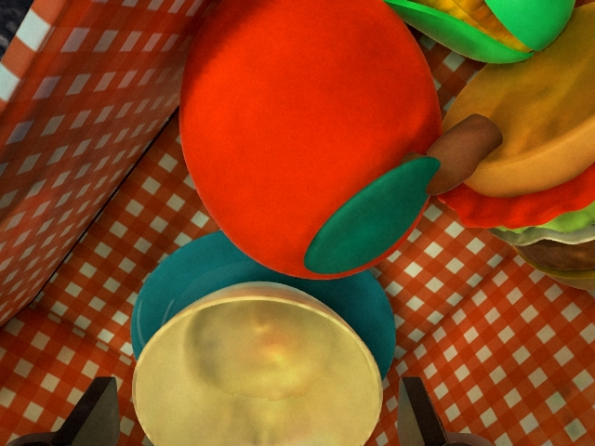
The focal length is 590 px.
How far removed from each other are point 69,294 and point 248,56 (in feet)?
0.450

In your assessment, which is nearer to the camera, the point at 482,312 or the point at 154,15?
the point at 154,15

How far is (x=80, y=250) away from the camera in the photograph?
220mm

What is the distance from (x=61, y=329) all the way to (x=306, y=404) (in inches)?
3.89

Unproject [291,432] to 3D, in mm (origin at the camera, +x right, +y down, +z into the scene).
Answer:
(-2, 79, 224)

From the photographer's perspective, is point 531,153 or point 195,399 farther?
point 195,399

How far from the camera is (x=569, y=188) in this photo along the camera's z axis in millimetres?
136

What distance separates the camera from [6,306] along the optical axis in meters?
0.197

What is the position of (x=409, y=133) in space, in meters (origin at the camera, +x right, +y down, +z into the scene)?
(0.028, -0.023, 0.150)

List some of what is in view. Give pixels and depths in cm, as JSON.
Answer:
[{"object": "red toy fruit", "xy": [344, 95], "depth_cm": 13.6}]

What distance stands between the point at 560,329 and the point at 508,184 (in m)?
0.069

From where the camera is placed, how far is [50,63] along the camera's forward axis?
0.336 feet

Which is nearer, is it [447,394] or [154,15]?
[154,15]

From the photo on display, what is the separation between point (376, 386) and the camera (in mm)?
195

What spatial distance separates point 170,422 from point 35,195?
4.09 inches

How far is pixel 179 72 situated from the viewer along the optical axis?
0.170 meters

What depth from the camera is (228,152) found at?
137 millimetres

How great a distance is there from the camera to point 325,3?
0.140 metres
